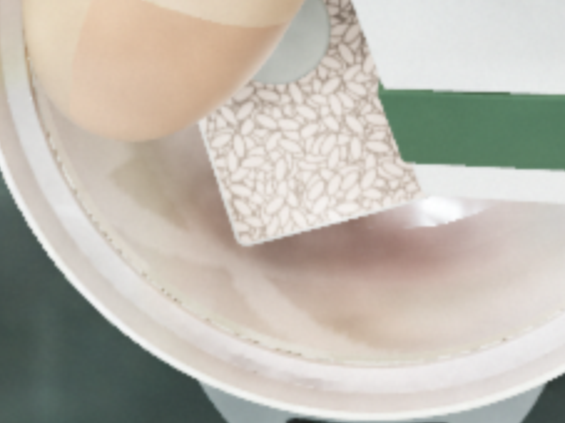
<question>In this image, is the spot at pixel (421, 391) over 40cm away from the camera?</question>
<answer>No.</answer>
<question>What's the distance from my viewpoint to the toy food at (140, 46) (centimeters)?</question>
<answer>20.1</answer>
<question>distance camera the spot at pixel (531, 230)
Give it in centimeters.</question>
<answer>25.9</answer>
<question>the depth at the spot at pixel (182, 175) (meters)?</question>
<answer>0.267</answer>
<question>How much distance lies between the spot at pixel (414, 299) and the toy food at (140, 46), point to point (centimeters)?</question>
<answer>8.2</answer>
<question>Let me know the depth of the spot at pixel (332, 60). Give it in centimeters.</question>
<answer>23.7</answer>
